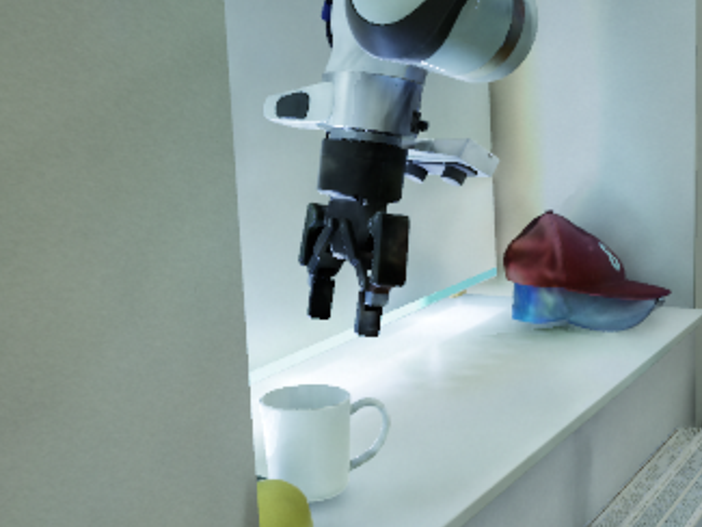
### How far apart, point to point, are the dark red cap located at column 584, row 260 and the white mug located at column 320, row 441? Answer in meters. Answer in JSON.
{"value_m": 0.79}

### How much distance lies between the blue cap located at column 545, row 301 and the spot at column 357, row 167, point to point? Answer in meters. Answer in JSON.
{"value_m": 0.91}

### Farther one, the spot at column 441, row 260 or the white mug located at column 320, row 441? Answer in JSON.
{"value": "spot at column 441, row 260"}

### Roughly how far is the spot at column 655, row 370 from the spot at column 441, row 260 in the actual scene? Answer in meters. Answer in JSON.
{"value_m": 0.39}

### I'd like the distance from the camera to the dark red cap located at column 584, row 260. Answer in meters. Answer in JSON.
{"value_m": 1.72}

